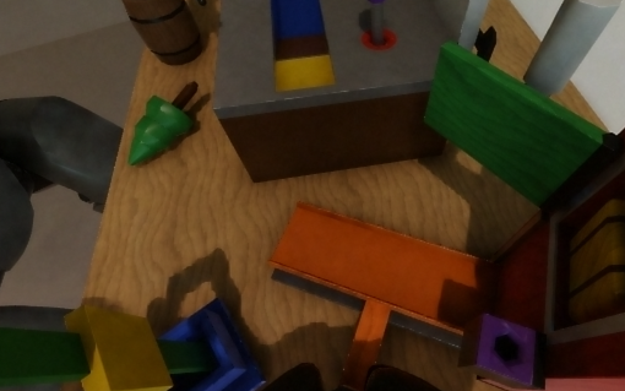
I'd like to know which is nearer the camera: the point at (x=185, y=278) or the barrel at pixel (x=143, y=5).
point at (x=185, y=278)
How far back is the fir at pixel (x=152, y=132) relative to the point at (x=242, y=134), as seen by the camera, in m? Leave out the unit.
0.047
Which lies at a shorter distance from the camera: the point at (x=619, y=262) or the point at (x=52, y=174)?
point at (x=619, y=262)
